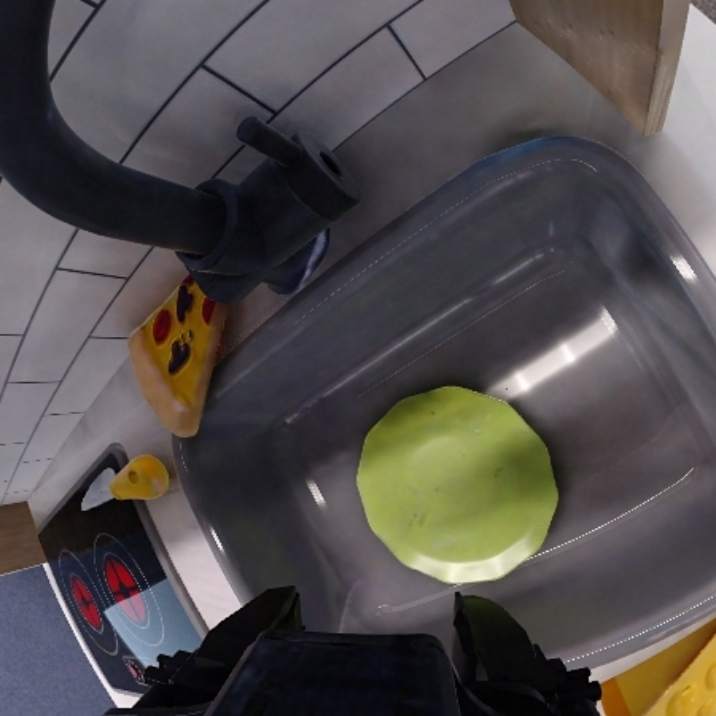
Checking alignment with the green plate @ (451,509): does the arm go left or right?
right

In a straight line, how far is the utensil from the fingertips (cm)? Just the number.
14.6

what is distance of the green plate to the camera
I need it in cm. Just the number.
19.6

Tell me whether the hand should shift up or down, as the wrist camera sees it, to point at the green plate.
up

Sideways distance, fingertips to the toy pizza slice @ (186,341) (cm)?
left 8.7

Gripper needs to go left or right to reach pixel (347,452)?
left

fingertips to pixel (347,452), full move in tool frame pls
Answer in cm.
left 2.1, up 3.9, forward 11.6

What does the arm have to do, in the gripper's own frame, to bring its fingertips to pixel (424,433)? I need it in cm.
right 1.9, up 5.2, forward 9.3

